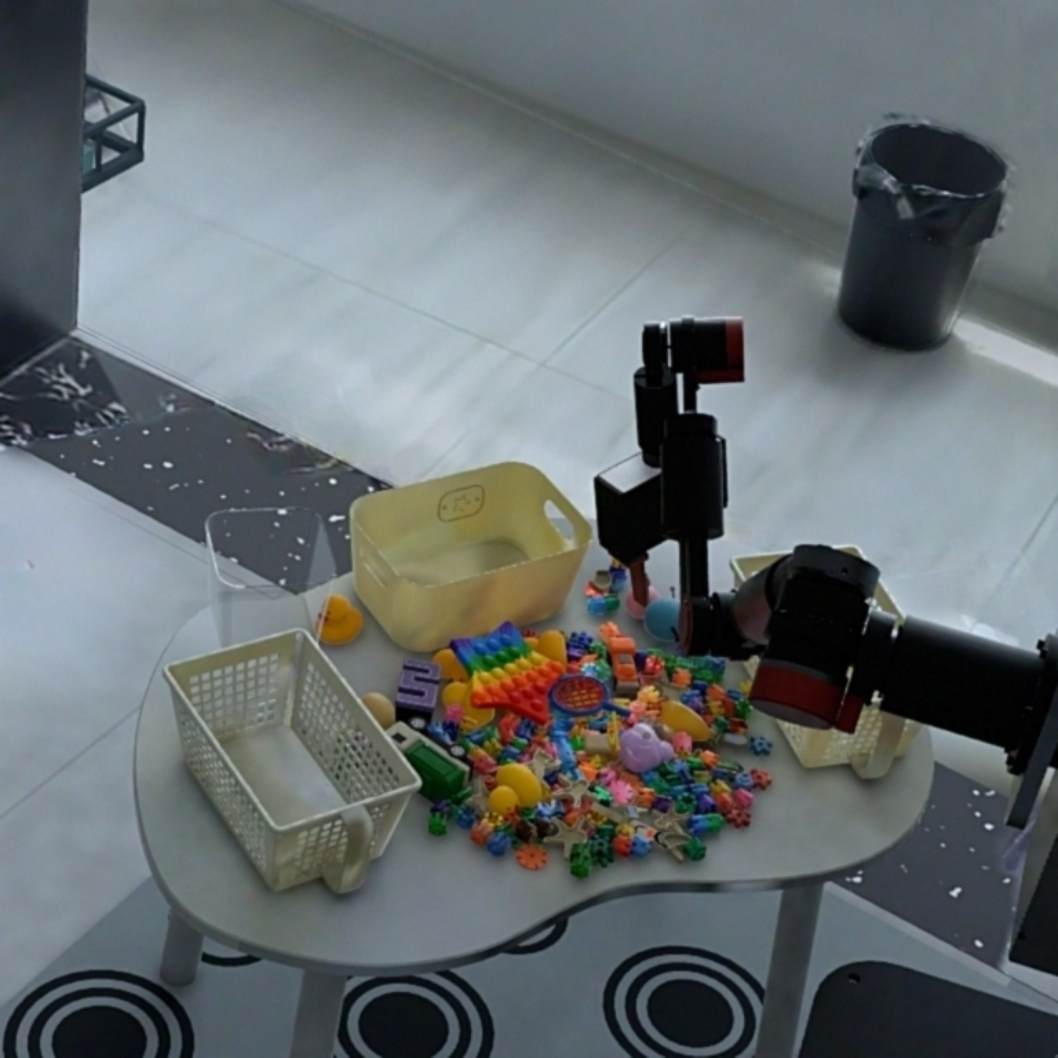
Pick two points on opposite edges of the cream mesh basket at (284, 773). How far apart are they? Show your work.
Actual size ≈ 16.9 cm
Edges: (216, 807), (364, 706)
Size in pixels = √((364 − 216)² + (807 − 706)²) = 179 px
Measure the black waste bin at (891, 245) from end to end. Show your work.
Actual size ≈ 38.2 cm
Edges: (902, 351), (939, 126)
Size in pixels = √((939 − 902)² + (351 − 126)²) = 228 px
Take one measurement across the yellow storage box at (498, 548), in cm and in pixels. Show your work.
Actual size ≈ 26.0 cm
Edges: (354, 583), (591, 526)
Size in pixels = √((591 − 354)² + (583 − 526)²) = 244 px
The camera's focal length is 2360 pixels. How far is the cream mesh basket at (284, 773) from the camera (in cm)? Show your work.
Distance from the camera = focal length × actual size / size in pixels = 2360 × 16.9 / 179 = 222.8 cm
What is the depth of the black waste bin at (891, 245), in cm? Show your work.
Distance from the camera = focal length × actual size / size in pixels = 2360 × 38.2 / 228 = 395.4 cm
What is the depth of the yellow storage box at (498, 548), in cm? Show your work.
Distance from the camera = focal length × actual size / size in pixels = 2360 × 26.0 / 244 = 251.5 cm
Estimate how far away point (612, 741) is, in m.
2.37
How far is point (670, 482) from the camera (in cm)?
225.6
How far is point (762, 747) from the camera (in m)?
2.41
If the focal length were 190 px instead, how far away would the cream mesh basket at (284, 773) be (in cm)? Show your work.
Distance from the camera = focal length × actual size / size in pixels = 190 × 16.9 / 179 = 17.9 cm
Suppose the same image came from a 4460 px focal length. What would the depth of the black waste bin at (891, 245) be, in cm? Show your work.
Distance from the camera = focal length × actual size / size in pixels = 4460 × 38.2 / 228 = 747.2 cm
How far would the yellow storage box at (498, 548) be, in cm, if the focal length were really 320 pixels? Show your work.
Distance from the camera = focal length × actual size / size in pixels = 320 × 26.0 / 244 = 34.1 cm
